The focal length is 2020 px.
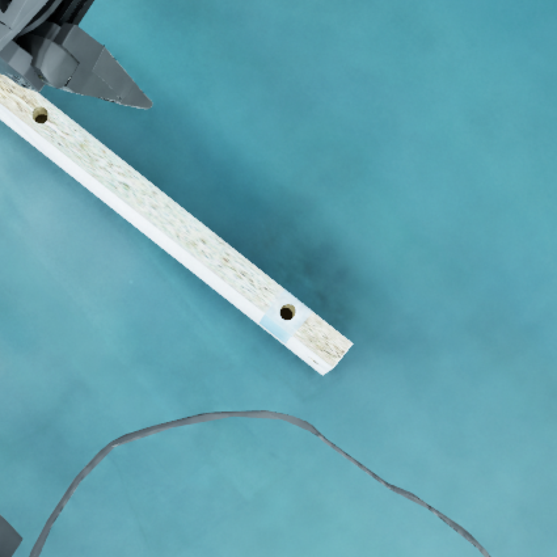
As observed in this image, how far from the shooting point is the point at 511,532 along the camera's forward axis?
101.7 cm

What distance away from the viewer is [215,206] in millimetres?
1024

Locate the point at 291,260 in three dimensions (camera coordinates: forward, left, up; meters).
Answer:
(1.024, -0.007, 0.009)

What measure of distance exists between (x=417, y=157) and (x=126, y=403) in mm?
193

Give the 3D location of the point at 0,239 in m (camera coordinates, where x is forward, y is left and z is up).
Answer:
(1.015, 0.139, 0.020)

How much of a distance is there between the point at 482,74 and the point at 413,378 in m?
0.162

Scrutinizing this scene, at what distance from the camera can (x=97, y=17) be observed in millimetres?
1031

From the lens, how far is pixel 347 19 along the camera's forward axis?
3.413 feet

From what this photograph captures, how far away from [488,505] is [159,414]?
0.171 m

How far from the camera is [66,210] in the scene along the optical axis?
1.019 meters

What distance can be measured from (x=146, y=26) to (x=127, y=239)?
110 millimetres

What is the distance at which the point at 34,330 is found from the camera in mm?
1011

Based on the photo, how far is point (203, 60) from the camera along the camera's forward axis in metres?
1.032

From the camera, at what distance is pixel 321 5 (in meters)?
1.040
